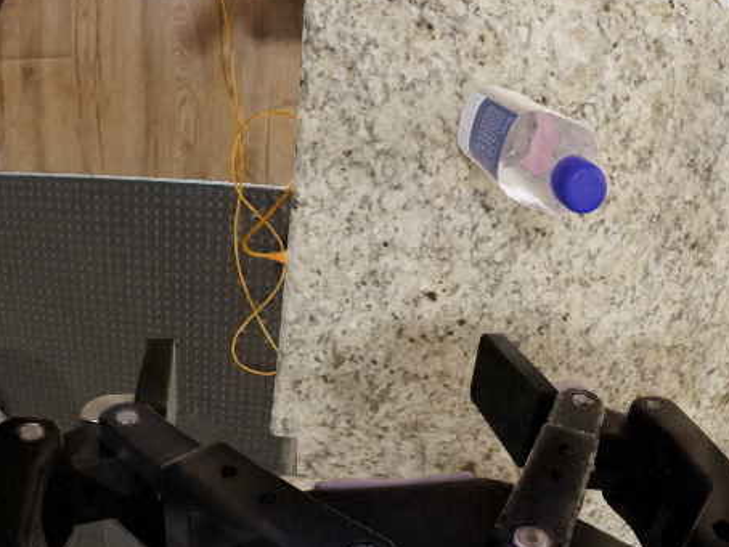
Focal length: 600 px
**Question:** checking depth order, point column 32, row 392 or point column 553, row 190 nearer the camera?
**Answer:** Of point column 553, row 190 and point column 32, row 392, the one nearer the lens is point column 553, row 190.

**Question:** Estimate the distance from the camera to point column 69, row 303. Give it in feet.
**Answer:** Point column 69, row 303 appears at a camera distance of 4.7 feet.

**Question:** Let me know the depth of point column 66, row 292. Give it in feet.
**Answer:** The photo places point column 66, row 292 at a depth of 4.7 feet.

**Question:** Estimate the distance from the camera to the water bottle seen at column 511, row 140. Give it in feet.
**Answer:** The water bottle seen at column 511, row 140 lies at roughly 1.2 feet from the camera.

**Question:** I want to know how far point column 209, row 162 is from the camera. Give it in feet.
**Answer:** The depth of point column 209, row 162 is 4.3 feet.

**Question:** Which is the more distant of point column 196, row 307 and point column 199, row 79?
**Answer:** Of point column 196, row 307 and point column 199, row 79, the one farther from the camera is point column 196, row 307.

